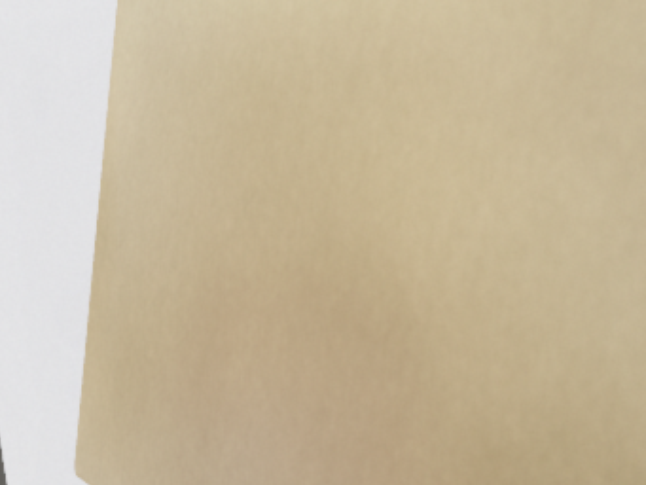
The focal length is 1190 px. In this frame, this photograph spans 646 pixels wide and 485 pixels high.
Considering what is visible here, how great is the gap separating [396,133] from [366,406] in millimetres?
51

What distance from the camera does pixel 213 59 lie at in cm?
28.1

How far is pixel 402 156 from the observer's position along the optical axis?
21.9 cm

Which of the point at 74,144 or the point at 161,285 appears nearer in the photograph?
the point at 161,285

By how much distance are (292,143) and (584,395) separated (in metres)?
0.096

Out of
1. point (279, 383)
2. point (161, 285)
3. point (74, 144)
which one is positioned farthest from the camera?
point (74, 144)

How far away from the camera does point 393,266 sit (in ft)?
0.719

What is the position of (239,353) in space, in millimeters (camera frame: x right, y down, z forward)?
(-18, 24, 264)

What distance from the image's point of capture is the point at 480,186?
200 millimetres

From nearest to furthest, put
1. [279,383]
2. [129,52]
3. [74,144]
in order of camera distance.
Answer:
[279,383], [129,52], [74,144]

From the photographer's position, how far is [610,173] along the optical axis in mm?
176

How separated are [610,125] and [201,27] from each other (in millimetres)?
135

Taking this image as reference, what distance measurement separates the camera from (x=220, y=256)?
0.273 m

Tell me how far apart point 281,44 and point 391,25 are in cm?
3.9

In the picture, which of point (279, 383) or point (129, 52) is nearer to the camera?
point (279, 383)

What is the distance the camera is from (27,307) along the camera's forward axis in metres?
0.699

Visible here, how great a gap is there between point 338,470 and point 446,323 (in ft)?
0.142

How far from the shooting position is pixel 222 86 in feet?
0.906

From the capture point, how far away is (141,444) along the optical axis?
30.2cm

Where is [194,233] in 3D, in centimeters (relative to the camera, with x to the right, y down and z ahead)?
(-3.0, -0.2, 28.4)

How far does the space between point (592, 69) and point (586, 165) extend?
15 mm

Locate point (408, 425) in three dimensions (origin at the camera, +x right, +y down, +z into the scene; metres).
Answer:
(0.015, 0.033, 0.213)

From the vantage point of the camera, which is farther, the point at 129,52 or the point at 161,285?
the point at 129,52
